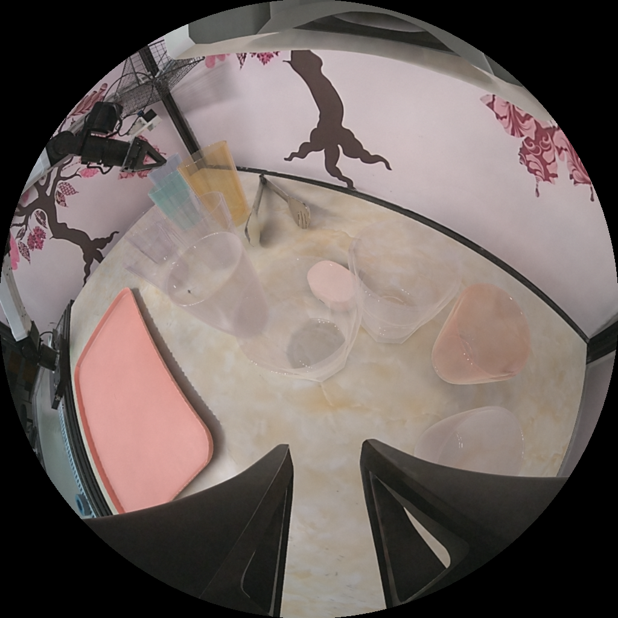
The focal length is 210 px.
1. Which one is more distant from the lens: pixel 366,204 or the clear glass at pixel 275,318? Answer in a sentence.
Pixel 366,204 is the farther one.
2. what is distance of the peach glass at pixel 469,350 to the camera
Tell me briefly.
6.5 inches from the camera.
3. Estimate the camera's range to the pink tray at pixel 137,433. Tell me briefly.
About 7.4 inches from the camera.
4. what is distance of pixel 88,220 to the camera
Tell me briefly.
Close to 15.6 inches.
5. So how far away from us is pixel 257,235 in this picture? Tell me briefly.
Around 11.8 inches.
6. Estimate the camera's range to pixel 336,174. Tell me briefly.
13.9 inches or so.
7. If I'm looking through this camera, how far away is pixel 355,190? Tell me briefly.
13.8 inches or so.
